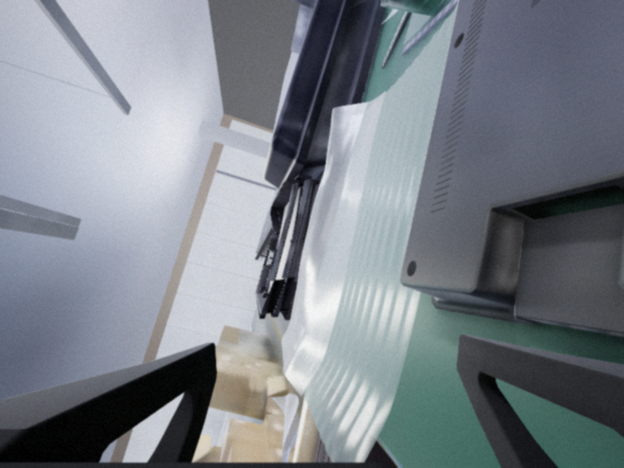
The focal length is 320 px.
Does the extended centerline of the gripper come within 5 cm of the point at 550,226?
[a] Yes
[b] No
b

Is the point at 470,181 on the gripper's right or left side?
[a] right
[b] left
a

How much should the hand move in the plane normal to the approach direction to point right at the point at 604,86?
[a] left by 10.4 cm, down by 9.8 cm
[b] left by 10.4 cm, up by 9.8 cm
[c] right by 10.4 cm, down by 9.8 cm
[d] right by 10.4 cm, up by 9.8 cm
d

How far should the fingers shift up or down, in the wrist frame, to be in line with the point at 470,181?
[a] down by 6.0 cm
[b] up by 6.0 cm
b

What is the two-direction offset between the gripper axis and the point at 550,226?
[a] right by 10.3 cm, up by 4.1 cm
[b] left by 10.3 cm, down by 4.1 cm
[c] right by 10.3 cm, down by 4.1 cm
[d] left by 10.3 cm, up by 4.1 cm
a

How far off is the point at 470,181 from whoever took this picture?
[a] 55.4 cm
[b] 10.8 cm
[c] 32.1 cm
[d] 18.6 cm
d

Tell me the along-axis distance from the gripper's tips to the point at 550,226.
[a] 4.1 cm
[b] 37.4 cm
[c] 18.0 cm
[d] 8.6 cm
a

